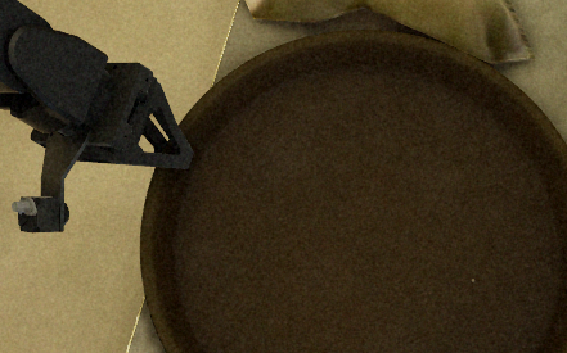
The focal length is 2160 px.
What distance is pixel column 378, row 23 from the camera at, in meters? 1.71 meters
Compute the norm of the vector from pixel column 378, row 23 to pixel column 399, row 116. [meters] 0.08 meters
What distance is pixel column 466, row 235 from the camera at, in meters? 1.66 meters
